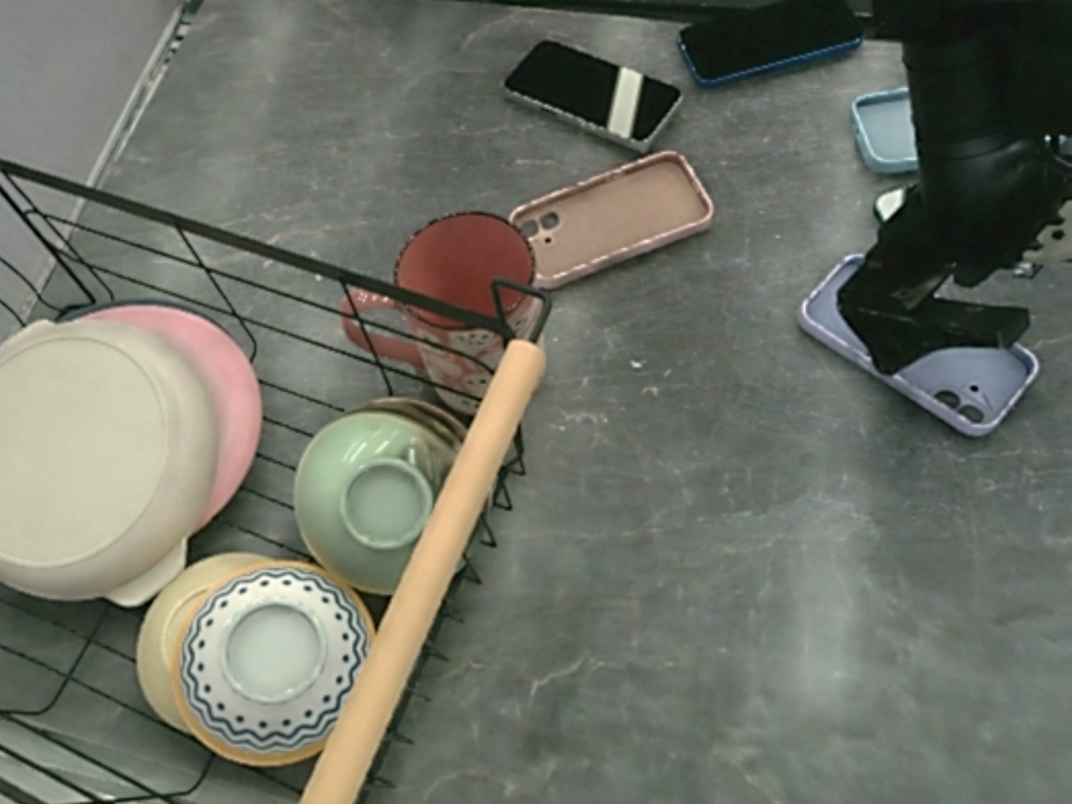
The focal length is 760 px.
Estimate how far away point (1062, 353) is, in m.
0.53
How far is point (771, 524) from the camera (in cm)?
50.9
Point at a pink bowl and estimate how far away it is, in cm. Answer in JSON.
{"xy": [212, 357], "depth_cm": 54.0}
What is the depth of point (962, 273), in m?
0.52
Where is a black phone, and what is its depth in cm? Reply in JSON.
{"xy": [572, 93], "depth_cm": 65.1}
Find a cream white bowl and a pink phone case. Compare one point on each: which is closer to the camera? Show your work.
Cream white bowl: pixel (101, 450), depth ≈ 49.2 cm
Pink phone case: pixel (634, 199), depth ≈ 61.1 cm
Depths: 49.2 < 61.1
Closer to the camera: cream white bowl
